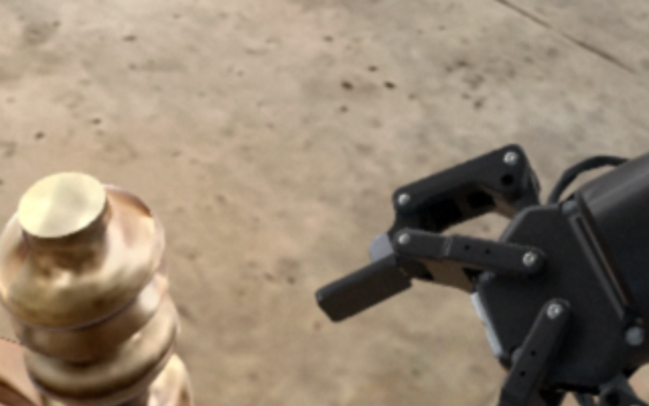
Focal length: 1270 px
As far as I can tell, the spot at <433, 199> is 53 centimetres from the camera.
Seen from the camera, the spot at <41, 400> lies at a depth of 61 centimetres.
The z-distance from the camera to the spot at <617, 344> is 46 centimetres.
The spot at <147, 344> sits 54 centimetres from the camera.
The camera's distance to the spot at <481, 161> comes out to 53 centimetres.
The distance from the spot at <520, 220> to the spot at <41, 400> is 25 centimetres.
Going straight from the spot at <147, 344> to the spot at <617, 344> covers 20 centimetres.
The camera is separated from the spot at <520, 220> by 51 centimetres.
